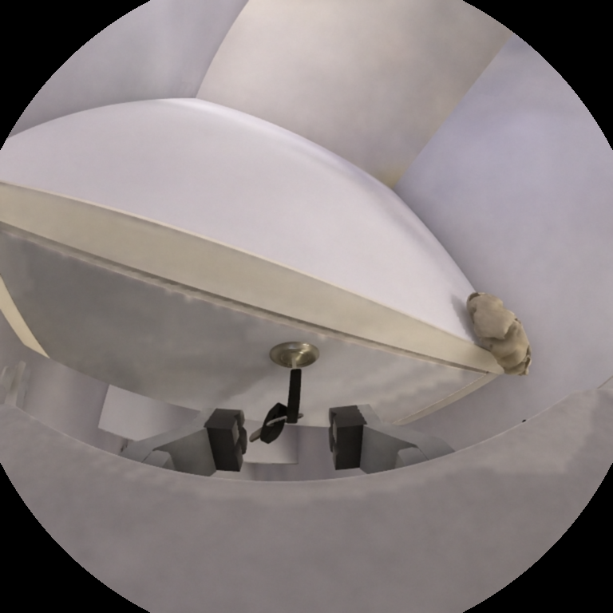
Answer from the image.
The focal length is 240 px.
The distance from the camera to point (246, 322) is 10.1 cm.
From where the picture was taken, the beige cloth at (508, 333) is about 11.8 cm away.
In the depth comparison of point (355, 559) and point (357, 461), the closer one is point (355, 559).
